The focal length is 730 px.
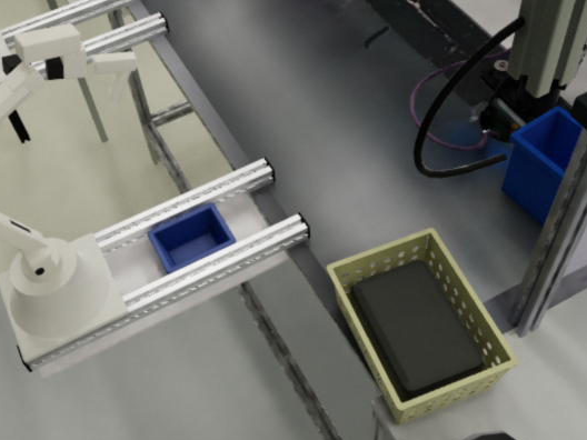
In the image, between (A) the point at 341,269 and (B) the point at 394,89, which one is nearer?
(A) the point at 341,269

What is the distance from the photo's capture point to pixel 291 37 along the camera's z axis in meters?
1.344

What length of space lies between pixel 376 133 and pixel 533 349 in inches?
16.55

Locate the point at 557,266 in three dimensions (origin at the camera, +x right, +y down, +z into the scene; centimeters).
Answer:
(29.7, 5.2, 84.2)

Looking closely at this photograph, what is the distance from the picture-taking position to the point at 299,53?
131.7cm

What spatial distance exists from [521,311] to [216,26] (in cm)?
77.3

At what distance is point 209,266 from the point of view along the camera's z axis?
103.7 centimetres

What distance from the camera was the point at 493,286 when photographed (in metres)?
1.024

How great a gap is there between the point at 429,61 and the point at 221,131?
0.387 meters

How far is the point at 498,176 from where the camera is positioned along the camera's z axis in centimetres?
113.5

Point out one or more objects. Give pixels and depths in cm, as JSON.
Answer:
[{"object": "pale yellow basket", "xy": [430, 358], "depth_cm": 89.2}, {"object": "small blue bin", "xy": [186, 239], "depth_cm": 110.7}]

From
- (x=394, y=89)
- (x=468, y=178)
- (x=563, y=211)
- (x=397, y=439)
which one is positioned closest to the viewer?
(x=563, y=211)

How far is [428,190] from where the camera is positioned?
112.5 cm

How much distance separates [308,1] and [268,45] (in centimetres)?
14.1

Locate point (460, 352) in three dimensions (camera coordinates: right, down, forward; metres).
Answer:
(0.200, 0.159, 0.895)

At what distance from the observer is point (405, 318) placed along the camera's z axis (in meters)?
0.924

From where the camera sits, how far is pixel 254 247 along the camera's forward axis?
104.2cm

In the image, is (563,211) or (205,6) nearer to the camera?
(563,211)
